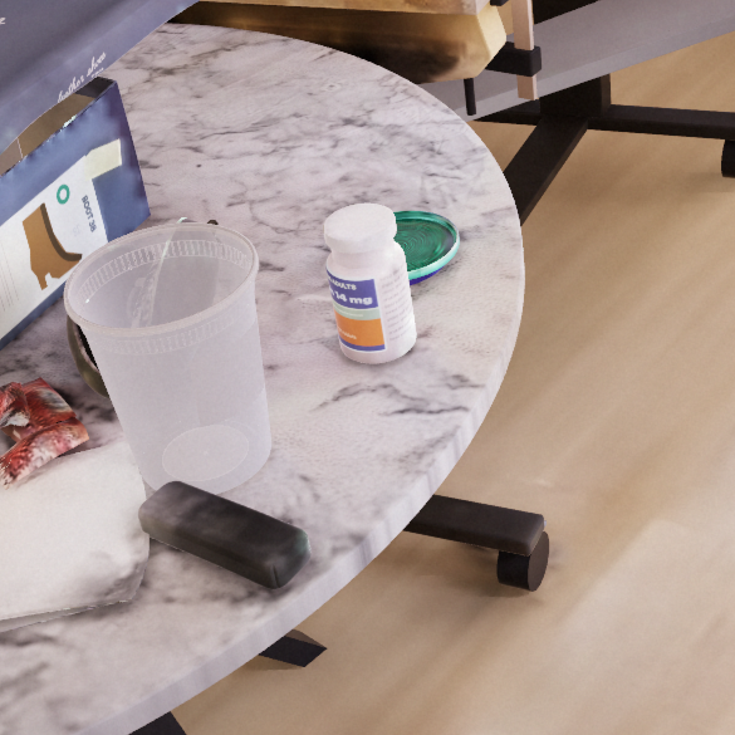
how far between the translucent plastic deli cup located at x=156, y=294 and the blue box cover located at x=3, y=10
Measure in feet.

0.9 feet

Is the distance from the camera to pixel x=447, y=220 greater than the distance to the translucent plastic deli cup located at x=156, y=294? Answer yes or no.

Yes

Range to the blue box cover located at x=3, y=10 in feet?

3.7 feet

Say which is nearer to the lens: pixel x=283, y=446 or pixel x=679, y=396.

Pixel x=283, y=446

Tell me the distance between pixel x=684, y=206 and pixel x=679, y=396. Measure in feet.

1.7 feet

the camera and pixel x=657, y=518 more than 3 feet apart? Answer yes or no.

Yes

